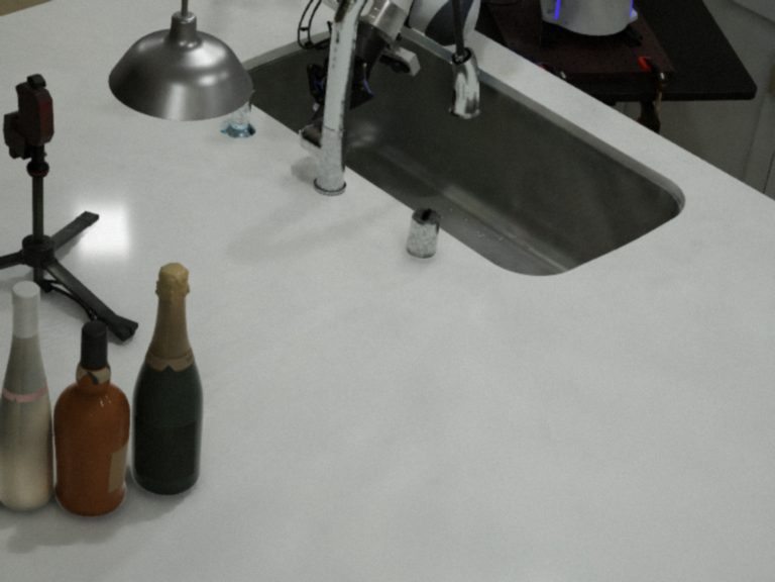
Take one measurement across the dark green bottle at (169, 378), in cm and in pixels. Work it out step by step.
Physical size: about 7.7 cm
Edges: (136, 378), (201, 379)
Size in the image = sqrt((201 - 136)^2 + (379 - 378)^2) = 65 px
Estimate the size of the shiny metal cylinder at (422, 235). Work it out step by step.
Physical size: about 7.4 cm
Edges: (420, 258), (426, 208)
Size in the image = sqrt((426 - 420)^2 + (258 - 208)^2) = 50 px
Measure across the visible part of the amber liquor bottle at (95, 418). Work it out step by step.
Physical size: about 8.9 cm
Edges: (53, 418), (130, 418)
Size in the image = 130 - 53 = 77 px
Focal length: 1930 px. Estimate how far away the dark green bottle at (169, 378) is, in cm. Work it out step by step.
Depth = focal length * physical size / size in the image = 1930 * 7.7 / 65 = 228.6 cm
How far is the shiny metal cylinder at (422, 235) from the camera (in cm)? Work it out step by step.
Depth = focal length * physical size / size in the image = 1930 * 7.4 / 50 = 285.6 cm
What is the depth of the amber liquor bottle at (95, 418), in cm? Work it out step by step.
Depth = focal length * physical size / size in the image = 1930 * 8.9 / 77 = 223.1 cm
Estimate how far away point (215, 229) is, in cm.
284.0
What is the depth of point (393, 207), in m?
2.938
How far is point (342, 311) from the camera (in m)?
2.708
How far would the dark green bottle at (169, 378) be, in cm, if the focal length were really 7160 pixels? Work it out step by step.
Depth = focal length * physical size / size in the image = 7160 * 7.7 / 65 = 848.2 cm
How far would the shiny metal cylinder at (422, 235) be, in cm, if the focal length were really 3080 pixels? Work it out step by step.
Depth = focal length * physical size / size in the image = 3080 * 7.4 / 50 = 455.8 cm
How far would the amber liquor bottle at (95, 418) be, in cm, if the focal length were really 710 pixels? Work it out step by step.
Depth = focal length * physical size / size in the image = 710 * 8.9 / 77 = 82.1 cm
